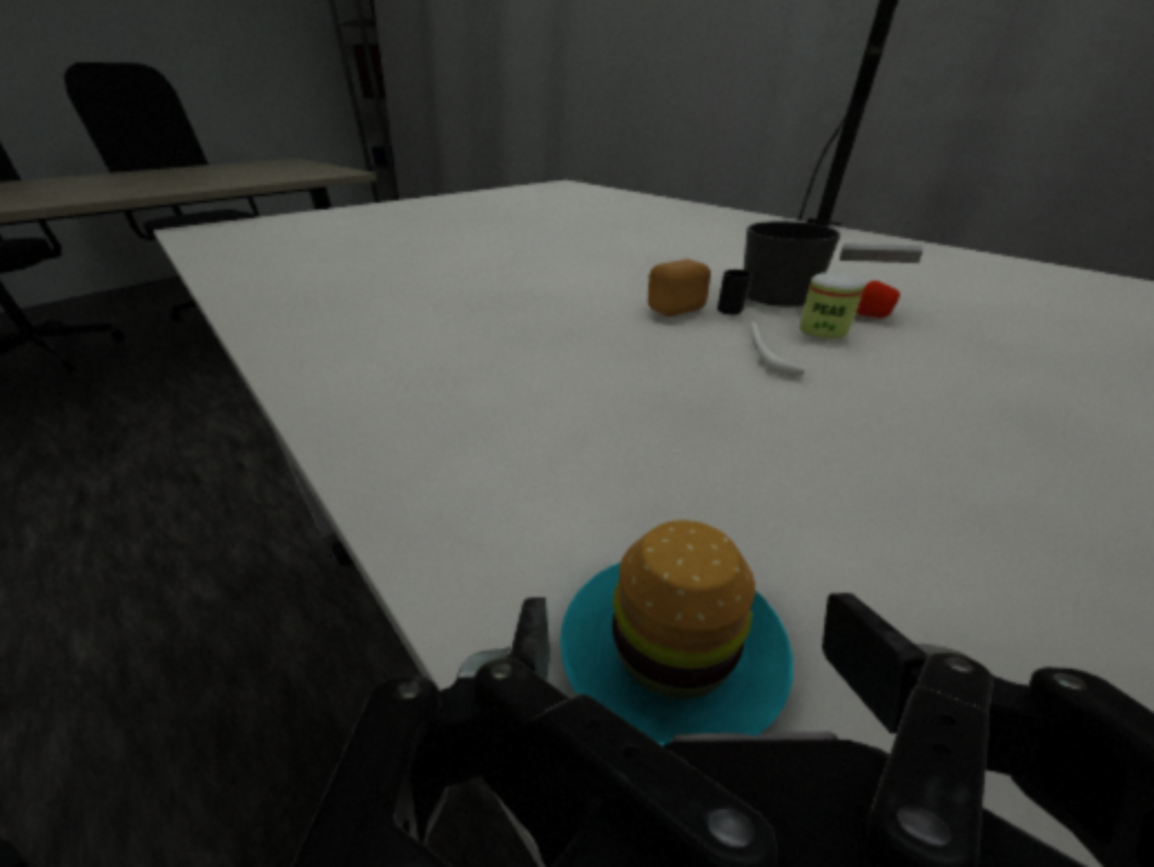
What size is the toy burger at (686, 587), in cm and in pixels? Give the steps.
Physical size: about 6.7 cm
Endpoints: (662, 694), (701, 523)
Size in pixels = sqrt((701 - 662)^2 + (694 - 523)^2) = 175 px
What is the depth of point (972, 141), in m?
1.196
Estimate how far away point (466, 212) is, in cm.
100.9
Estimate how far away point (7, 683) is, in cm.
110.7
